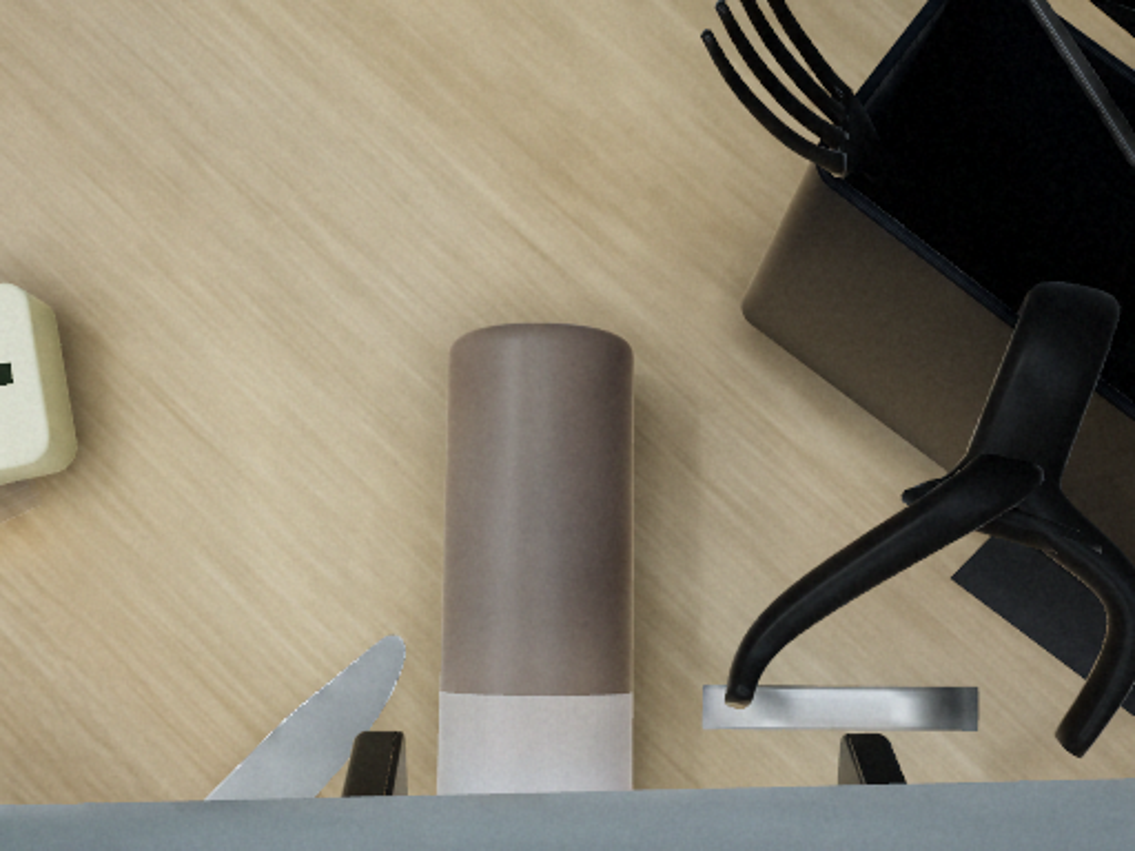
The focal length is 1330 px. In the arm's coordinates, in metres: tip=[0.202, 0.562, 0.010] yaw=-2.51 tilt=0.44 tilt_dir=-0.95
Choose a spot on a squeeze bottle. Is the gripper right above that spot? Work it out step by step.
Squeeze bottle: pixel (508, 665)
Where the gripper would land: (600, 719)
Offset right in the image ≈ -0.022 m
Offset up in the image ≈ 0.012 m
Image right, in the arm's axes = (cos(yaw), sin(yaw)) = (cos(-2.51), sin(-2.51)) = (-0.807, -0.590)
Image up, in the arm's axes = (-sin(yaw), cos(yaw)) = (0.590, -0.807)
Move = offset right × image right + offset up × image up = -0.022 × (-0.807, -0.590) + 0.012 × (0.590, -0.807) = (0.025, 0.003) m
Target = tip + move = (0.202, 0.562) + (0.025, 0.003) = (0.227, 0.565) m
Length of the move = √(0.025² + 0.003²) = 0.025 m
Lined up (within 0.02 m)? 0.025 ≥ 0.02, so no
